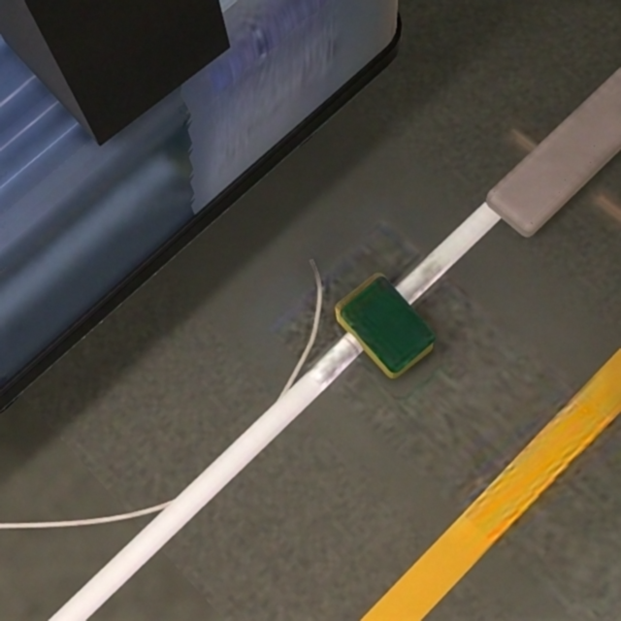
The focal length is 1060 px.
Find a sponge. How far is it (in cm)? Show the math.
Pixel: (367, 310)
Edge pixels: (353, 290), (416, 361)
Size in the image = √((416 − 353)² + (361 − 290)²) = 95 px
True size ≈ 10.7 cm
Distance = focal length × true size ÷ size in the image = 1060 × 10.7 ÷ 95 = 119.4 cm
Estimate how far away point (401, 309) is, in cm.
117.7
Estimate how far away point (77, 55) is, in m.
0.770
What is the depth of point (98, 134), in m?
0.860
